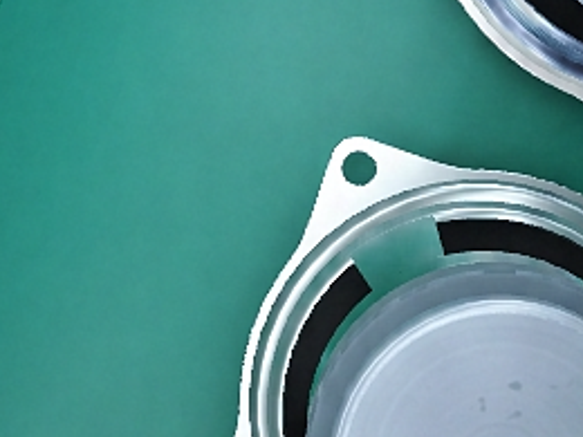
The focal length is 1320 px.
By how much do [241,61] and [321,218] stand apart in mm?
25

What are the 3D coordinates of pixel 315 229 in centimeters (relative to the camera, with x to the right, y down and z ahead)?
(0.3, 0.2, 18.6)

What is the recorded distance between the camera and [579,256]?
0.607 ft

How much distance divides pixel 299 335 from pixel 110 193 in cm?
3.4

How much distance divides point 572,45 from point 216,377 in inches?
2.71

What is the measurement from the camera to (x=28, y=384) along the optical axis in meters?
0.192

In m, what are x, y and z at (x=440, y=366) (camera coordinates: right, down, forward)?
(0.018, 0.017, 0.154)

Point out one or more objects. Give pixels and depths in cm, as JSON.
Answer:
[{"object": "silver speaker driver", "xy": [480, 314], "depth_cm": 15.3}]

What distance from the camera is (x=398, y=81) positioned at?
0.186m

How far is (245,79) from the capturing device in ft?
0.612

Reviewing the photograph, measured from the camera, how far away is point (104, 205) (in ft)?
0.621

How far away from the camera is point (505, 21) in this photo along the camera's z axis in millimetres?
180

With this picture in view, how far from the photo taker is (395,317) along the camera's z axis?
0.157 meters

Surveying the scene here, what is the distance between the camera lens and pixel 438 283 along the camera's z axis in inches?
6.16

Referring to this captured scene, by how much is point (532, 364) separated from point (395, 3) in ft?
0.191
